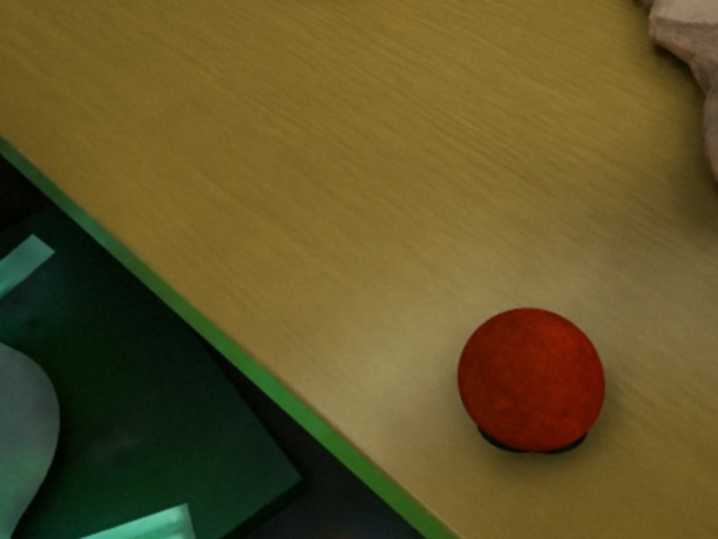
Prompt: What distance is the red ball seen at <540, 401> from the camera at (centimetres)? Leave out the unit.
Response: 22.4

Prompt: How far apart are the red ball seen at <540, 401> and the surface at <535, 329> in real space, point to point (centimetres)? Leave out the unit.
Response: 2.1

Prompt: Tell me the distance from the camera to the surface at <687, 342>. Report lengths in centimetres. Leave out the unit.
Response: 27.0

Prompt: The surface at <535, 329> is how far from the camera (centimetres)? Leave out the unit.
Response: 22.8

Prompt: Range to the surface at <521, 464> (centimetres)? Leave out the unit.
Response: 24.9

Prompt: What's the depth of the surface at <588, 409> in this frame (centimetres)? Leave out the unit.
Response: 23.0

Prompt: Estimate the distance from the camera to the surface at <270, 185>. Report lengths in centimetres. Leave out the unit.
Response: 35.3

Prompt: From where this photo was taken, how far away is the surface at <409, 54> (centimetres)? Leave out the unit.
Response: 40.2

